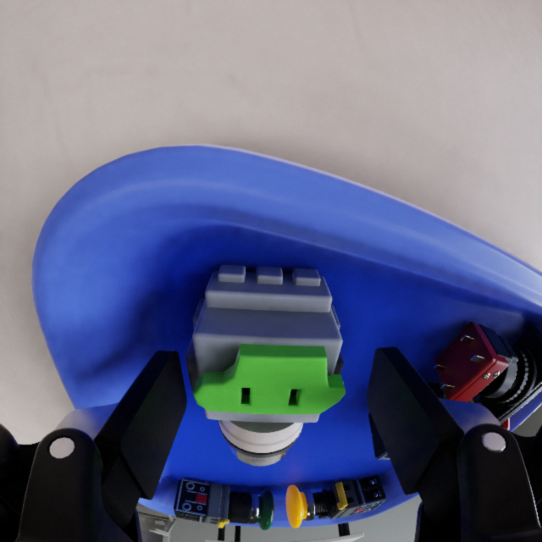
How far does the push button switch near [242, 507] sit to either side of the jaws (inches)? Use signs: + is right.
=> -0.9
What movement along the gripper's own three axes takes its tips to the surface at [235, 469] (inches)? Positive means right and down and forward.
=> -1.1, 4.8, 1.8
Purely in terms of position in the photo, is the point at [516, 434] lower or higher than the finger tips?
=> lower
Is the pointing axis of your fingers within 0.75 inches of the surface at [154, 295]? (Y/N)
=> N
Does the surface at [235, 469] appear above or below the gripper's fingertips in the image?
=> below
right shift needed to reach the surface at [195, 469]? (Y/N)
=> N
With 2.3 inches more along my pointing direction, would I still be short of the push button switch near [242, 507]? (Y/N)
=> N
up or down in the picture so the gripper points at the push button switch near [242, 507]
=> down
